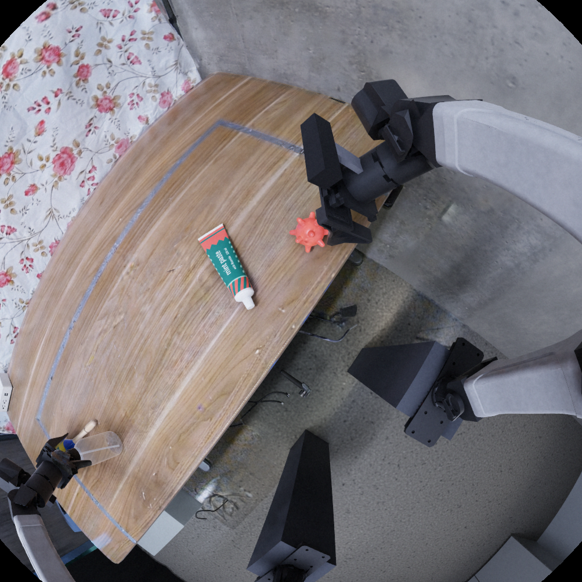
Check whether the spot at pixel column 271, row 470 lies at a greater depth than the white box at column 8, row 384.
Yes.
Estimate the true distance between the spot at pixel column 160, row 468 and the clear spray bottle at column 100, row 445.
13.5 cm.
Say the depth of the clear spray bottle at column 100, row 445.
36.5 cm.
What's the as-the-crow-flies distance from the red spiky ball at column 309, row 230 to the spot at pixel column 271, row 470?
128.1 cm.
